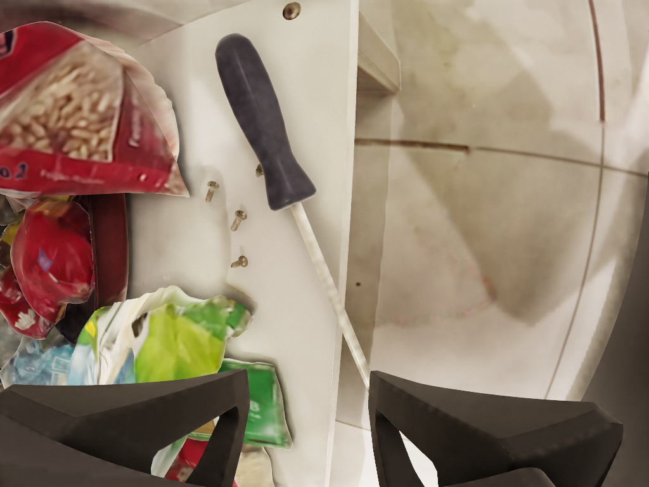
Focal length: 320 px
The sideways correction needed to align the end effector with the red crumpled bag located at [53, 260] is 10 inches to the left.
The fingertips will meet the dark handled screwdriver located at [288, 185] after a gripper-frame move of 0 inches to the left, 3 inches up and 2 inches forward.
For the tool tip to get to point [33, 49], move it 6 inches to the left, 6 inches up and 1 inch forward.
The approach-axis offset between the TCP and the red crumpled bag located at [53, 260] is 5 inches.
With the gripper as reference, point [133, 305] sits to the left.
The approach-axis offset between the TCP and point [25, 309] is 6 inches.
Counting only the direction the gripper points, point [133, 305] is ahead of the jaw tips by 5 inches.
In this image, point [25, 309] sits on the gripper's left.
